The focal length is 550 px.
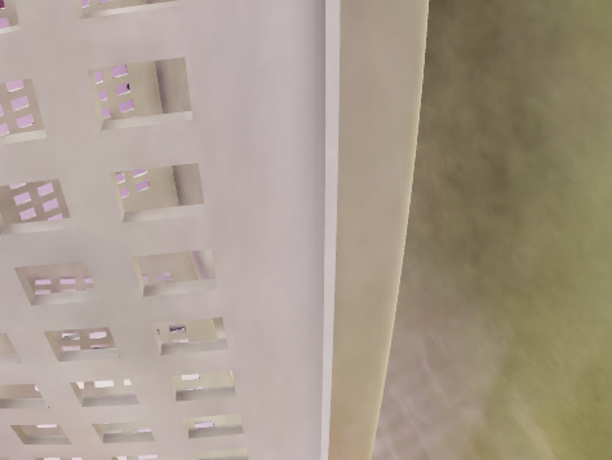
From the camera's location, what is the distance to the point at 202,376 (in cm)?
25.9

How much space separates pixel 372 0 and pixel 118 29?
2.2cm

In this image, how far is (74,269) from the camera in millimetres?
295

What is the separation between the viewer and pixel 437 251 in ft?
0.255

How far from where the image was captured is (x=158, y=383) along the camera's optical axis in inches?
2.76

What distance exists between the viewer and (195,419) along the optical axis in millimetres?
237

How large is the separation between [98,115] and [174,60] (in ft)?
0.645

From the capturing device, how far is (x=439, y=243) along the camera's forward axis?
7.6 centimetres

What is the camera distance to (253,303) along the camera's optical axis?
0.063 meters

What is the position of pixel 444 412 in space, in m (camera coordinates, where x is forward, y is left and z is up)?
(0.088, -0.023, -0.031)

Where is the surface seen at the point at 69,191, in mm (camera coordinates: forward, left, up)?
(50, 23, 4)

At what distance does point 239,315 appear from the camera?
0.064m

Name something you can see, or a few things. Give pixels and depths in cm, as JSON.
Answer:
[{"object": "white plastic bin", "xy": [318, 222], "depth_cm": 5.7}]

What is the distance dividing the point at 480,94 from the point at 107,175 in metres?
0.041
